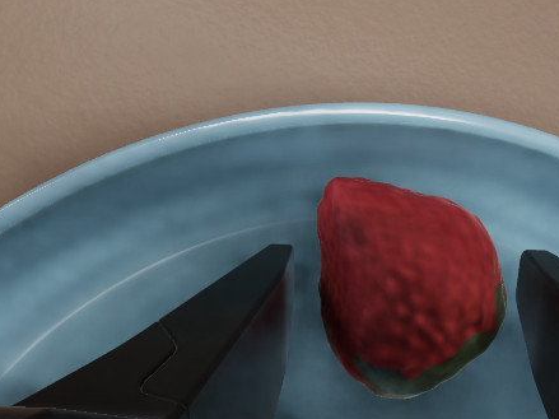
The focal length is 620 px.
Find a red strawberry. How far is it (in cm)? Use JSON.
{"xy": [418, 279], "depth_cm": 9.4}
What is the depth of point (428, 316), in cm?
9.3
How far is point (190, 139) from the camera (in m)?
0.094
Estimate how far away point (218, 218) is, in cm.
11.5
